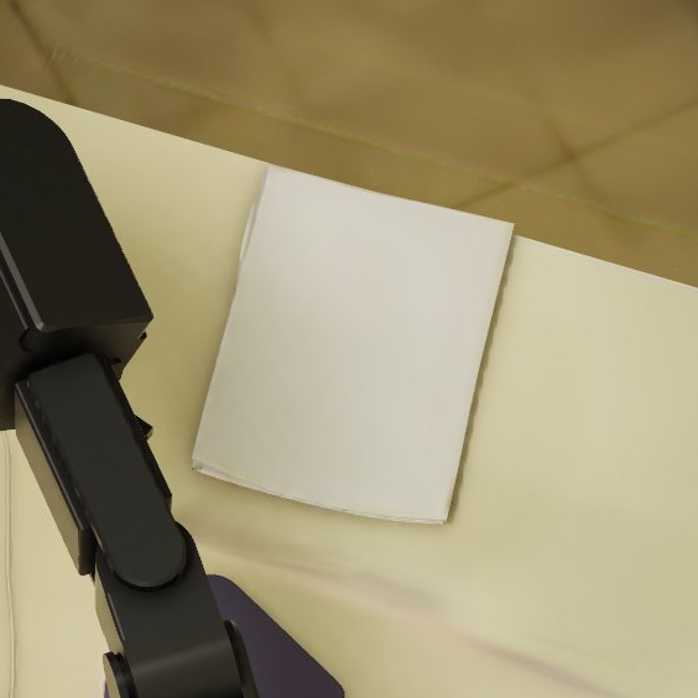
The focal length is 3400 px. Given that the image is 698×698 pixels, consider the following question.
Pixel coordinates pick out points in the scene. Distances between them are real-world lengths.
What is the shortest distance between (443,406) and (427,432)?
22 millimetres

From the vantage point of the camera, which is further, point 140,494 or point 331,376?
point 331,376

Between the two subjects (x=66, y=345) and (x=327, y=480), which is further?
(x=327, y=480)

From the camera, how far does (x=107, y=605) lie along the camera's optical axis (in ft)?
6.15

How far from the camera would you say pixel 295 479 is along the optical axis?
220.9 centimetres

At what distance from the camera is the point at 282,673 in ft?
7.06

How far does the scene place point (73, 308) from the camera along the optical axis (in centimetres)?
191.6

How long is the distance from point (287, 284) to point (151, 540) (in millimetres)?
431

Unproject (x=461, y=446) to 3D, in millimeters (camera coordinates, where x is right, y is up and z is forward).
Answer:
(73, -64, 2228)

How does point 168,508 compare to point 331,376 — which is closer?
point 168,508

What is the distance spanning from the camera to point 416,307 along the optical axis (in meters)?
2.27

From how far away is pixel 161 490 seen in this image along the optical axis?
1.90 m

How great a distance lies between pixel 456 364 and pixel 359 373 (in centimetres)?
6.5

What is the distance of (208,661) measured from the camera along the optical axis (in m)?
1.86

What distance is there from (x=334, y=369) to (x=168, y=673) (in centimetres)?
43.7

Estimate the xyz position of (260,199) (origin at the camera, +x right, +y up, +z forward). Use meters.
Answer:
(-0.060, 0.101, 2.303)

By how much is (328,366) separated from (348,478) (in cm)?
8.1

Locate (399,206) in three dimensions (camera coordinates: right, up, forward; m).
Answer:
(0.034, 0.097, 2.306)

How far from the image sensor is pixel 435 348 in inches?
89.01

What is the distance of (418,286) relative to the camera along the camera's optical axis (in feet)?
7.48

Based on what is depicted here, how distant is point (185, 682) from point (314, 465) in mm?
383
